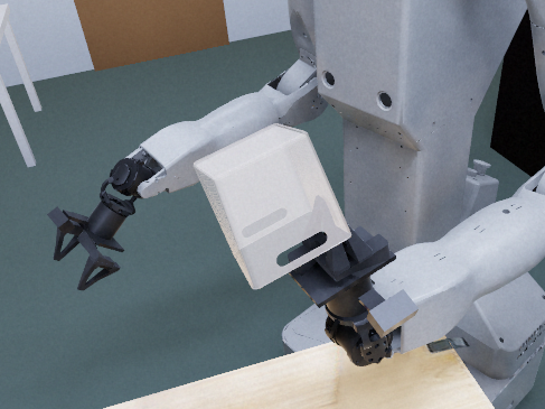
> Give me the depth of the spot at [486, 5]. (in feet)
2.9
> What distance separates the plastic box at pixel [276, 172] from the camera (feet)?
1.7
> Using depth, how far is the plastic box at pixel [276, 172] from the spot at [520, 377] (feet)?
3.8
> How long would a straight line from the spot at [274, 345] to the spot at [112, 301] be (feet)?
2.0
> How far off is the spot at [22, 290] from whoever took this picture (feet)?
6.9
